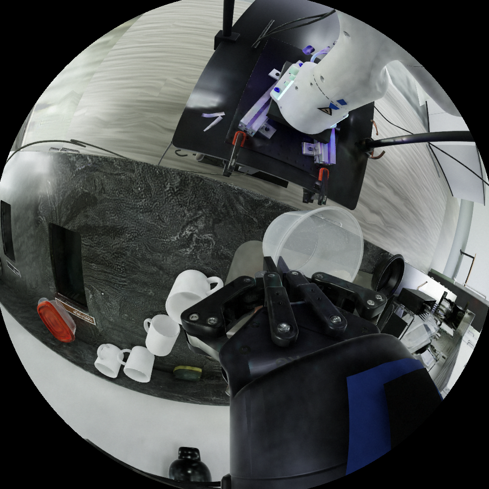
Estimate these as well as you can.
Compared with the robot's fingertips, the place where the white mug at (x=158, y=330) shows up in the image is lower.
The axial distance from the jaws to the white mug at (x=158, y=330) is 0.13 m.
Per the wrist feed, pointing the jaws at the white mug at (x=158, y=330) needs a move down.
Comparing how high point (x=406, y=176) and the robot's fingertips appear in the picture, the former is higher.
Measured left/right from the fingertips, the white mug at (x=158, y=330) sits 0.24 m left.
